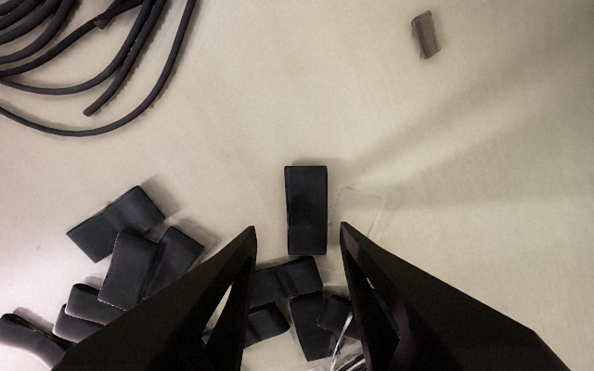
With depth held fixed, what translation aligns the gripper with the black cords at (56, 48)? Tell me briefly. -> Just 12.1 centimeters left and 8.9 centimeters up.
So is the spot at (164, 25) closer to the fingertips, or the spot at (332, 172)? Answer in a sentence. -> It's the spot at (332, 172).
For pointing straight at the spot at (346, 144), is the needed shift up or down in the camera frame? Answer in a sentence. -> Go up to aim at the spot at (346, 144).
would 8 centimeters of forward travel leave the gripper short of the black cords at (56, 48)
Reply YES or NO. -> NO.
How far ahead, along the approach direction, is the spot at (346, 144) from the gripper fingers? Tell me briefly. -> 2.7 centimeters in the pointing direction.
